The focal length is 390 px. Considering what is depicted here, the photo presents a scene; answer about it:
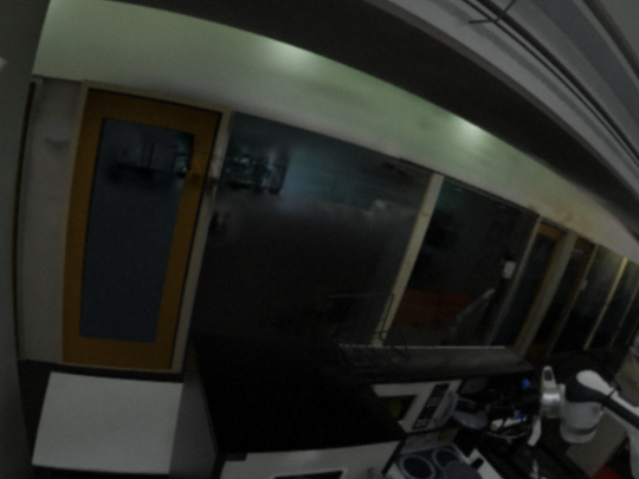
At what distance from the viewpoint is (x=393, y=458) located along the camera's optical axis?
561 mm

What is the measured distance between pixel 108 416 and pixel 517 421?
5.127 ft

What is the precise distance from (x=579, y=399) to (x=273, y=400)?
66.1cm

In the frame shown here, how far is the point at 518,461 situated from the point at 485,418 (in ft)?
1.799

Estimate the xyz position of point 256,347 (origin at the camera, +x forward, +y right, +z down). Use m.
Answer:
(0.686, -0.113, 0.195)

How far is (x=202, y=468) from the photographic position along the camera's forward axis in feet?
1.548

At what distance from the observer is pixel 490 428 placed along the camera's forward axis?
1.217m

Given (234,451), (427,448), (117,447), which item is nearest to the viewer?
(234,451)

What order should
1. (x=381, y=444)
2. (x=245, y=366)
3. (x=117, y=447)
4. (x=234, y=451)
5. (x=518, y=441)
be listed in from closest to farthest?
(x=234, y=451), (x=381, y=444), (x=245, y=366), (x=117, y=447), (x=518, y=441)

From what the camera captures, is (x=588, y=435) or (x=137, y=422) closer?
(x=588, y=435)

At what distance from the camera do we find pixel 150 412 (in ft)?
3.067

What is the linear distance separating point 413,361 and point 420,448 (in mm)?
462

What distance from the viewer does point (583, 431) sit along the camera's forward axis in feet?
2.236

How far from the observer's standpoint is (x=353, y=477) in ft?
1.786

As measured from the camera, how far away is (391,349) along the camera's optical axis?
84.0 cm

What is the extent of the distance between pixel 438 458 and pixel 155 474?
813 millimetres

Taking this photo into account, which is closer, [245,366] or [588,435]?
[245,366]

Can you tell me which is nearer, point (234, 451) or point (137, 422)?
point (234, 451)

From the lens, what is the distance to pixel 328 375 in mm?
666

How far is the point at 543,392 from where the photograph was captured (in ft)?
2.710

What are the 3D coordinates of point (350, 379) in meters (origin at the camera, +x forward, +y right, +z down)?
(0.675, 0.060, 0.249)

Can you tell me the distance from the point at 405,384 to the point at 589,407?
0.435 meters

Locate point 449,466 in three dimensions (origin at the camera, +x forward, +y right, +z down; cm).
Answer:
(91.2, 37.0, 60.7)
